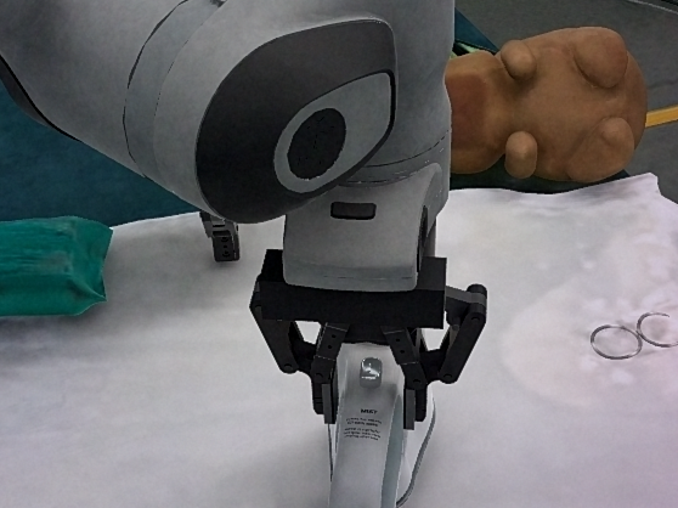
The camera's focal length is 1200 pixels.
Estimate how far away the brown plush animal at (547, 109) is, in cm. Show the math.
Physical size ≈ 13.1 cm
Endpoints: (543, 34), (551, 179)
Apparent size = √((551 - 543)² + (179 - 34)²) = 145 px
Distance = focal length · physical size / apparent size = 1200 · 13.1 / 145 = 108.4 cm
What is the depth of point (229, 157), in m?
0.483
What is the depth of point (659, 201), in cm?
105.3
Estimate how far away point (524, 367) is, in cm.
90.2
